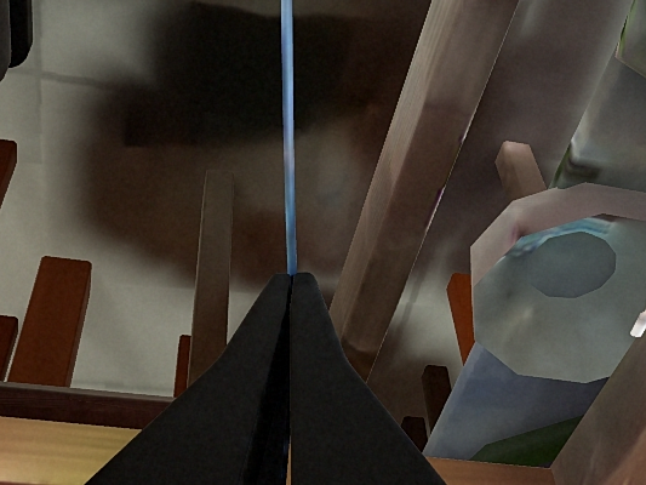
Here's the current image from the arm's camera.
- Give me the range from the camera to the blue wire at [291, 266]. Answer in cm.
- Approx. 15 centimeters
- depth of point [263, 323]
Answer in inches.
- Approx. 5 inches
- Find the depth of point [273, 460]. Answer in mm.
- Approx. 140 millimeters
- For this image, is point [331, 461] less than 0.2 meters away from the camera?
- Yes
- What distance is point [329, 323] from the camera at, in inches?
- Approx. 5 inches
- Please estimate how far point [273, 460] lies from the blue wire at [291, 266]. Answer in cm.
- Approx. 3 centimeters
